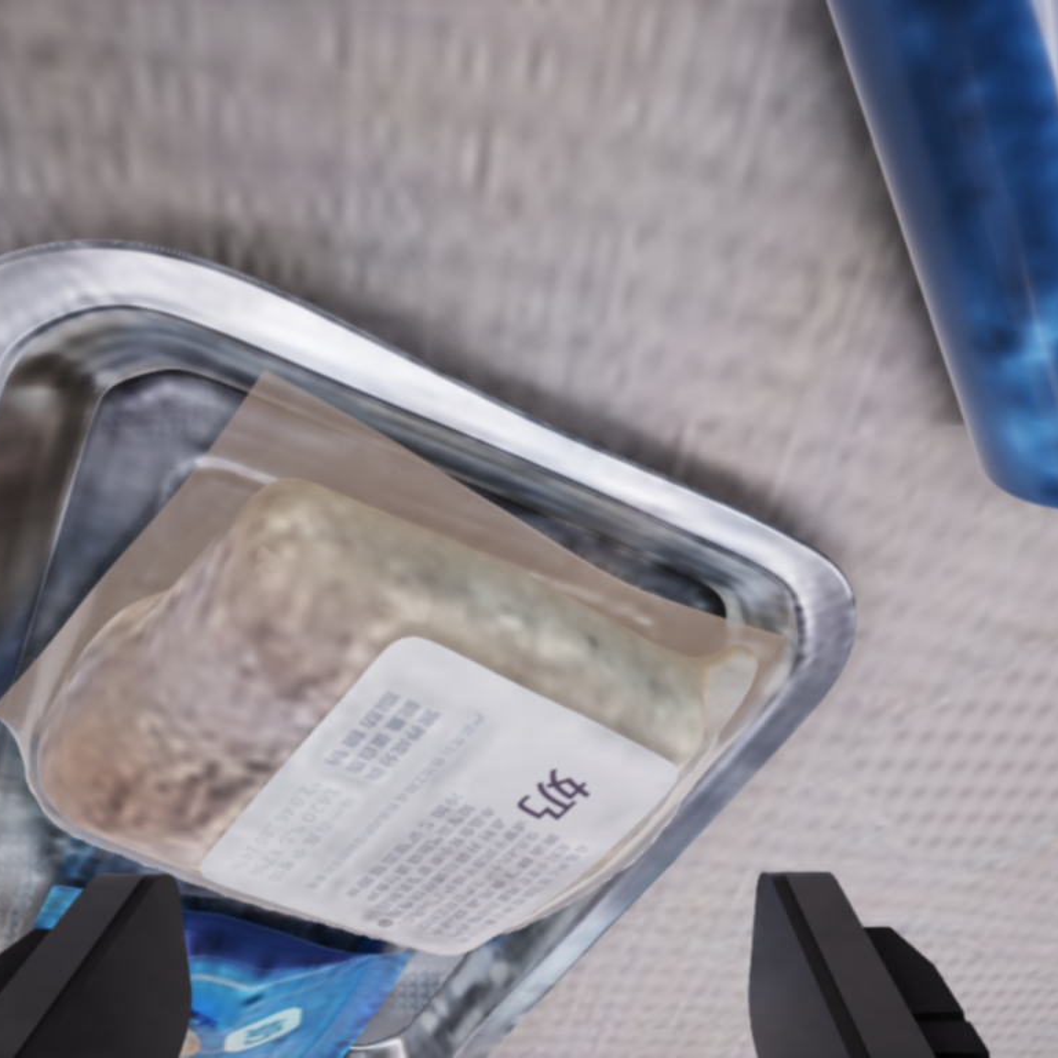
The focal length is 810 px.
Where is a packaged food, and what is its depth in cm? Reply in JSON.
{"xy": [284, 659], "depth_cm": 13.1}
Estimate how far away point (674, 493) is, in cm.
15.6
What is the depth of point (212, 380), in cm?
14.7
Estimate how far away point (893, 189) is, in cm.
12.7
